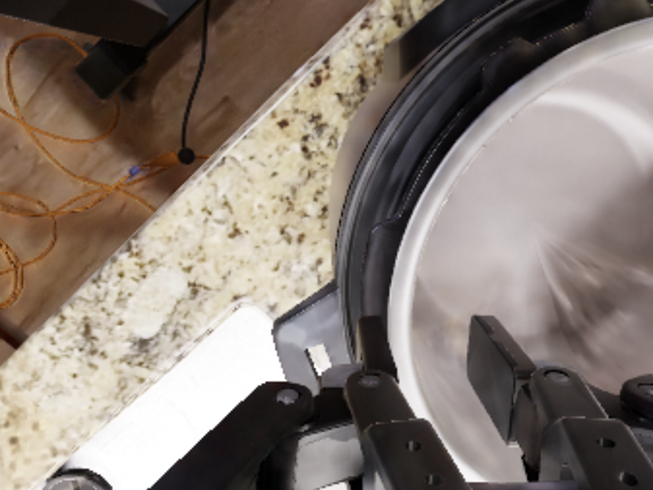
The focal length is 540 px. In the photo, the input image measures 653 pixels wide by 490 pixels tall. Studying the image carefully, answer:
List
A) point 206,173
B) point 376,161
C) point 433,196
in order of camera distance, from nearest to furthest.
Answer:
point 433,196 < point 376,161 < point 206,173

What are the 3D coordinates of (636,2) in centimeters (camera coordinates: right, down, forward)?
(10.0, -7.7, 17.3)

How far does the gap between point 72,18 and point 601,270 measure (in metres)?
0.72

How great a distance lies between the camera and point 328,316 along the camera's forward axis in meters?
0.21

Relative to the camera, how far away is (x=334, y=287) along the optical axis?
8.29 inches

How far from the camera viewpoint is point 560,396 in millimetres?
114

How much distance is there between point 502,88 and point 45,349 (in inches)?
15.32

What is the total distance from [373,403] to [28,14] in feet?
2.29

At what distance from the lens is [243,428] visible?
0.10 metres

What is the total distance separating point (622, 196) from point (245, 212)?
0.24 meters

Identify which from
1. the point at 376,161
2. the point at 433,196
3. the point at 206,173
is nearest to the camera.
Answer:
the point at 433,196

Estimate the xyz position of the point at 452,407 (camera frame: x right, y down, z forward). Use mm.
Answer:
(59, 76, 248)

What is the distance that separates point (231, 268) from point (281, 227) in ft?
0.16

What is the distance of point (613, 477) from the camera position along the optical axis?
0.08 meters

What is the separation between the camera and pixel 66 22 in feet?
2.39

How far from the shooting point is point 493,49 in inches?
7.51

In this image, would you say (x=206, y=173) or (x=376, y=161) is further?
(x=206, y=173)

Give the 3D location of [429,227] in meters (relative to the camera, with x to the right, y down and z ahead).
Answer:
(0.035, -0.005, 0.179)

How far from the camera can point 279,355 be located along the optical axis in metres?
0.22

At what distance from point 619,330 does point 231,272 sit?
26.4 cm

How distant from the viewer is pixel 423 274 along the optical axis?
0.32 m
